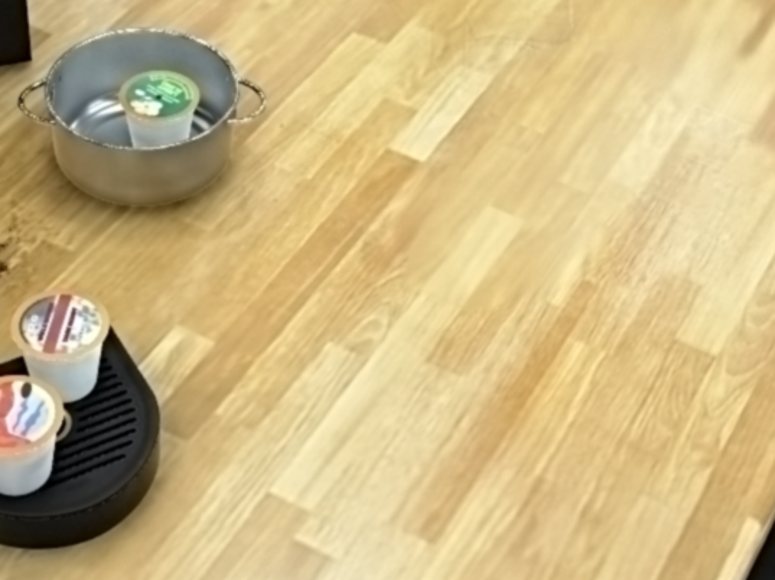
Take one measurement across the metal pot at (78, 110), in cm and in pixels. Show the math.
True span ≈ 12.8 cm
Edges: (72, 182), (209, 44)
Apparent span = √((209 - 72)² + (182 - 44)²) = 194 px
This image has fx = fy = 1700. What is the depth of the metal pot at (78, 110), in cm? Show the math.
Distance from the camera = focal length · true span / apparent span = 1700 · 12.8 / 194 = 112.2 cm
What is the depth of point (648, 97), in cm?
117.1
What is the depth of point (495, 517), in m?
0.90
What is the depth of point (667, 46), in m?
1.22
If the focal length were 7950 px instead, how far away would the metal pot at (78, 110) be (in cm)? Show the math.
Distance from the camera = focal length · true span / apparent span = 7950 · 12.8 / 194 = 524.5 cm
